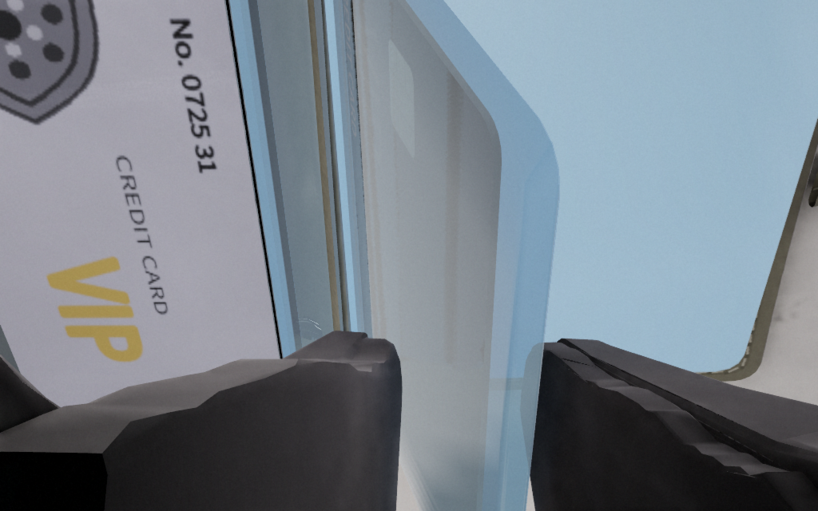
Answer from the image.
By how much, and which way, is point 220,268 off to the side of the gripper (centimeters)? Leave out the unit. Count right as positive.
-3.4
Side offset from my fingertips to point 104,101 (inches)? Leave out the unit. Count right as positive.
-1.8
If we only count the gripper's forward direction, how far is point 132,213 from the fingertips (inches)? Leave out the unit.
1.1
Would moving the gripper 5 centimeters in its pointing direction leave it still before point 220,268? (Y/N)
N
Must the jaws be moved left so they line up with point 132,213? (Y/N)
Y
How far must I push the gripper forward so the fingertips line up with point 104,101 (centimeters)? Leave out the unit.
2.9
